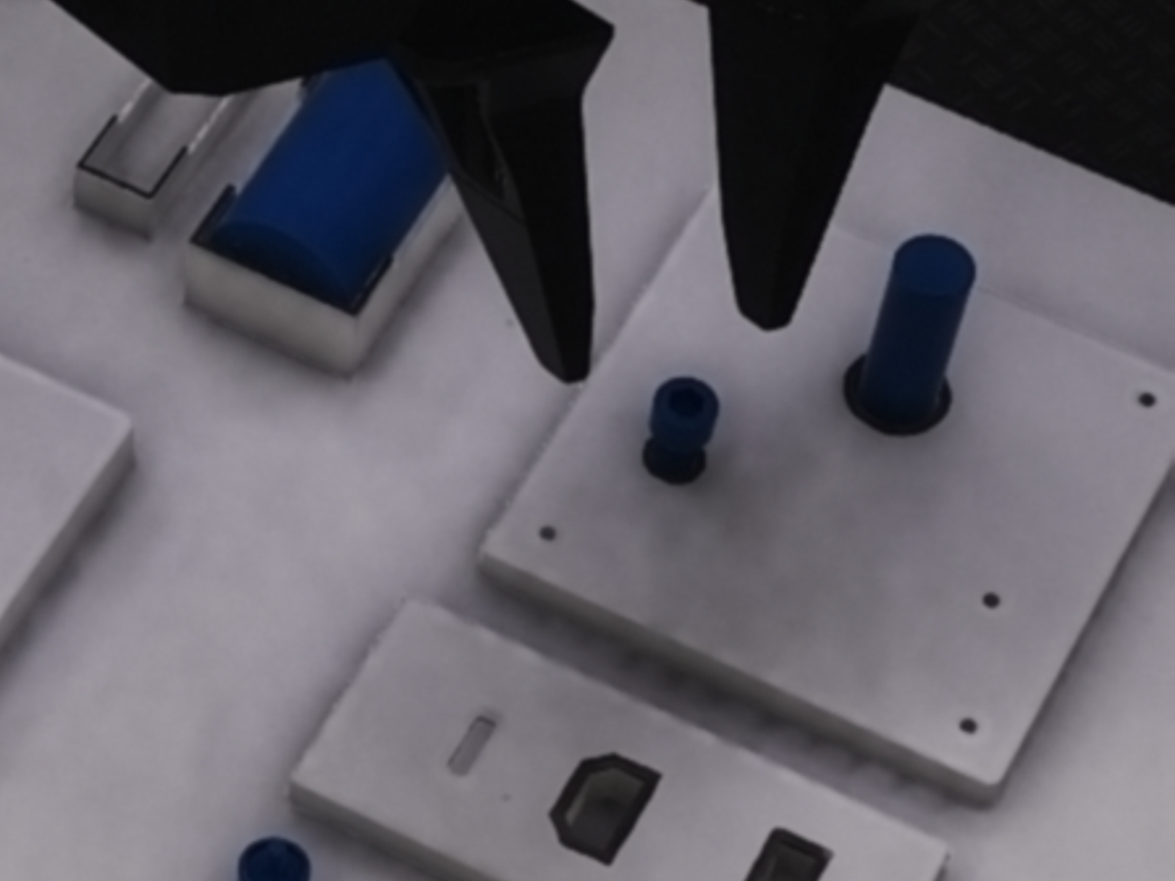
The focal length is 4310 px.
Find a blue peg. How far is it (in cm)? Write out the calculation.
Position in the image: (940, 279)
Opposite edges: (876, 317), (954, 341)
Size in pixels = √((954 − 876)² + (341 − 317)²) = 82 px
Physical size ≈ 1.6 cm
Depth = focal length × physical size / size in pixels = 4310 × 1.6 / 82 = 84.1 cm
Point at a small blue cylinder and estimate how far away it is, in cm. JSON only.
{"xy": [685, 426], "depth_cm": 83.9}
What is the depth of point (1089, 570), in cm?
84.8
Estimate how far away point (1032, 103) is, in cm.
92.6
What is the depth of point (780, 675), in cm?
83.3
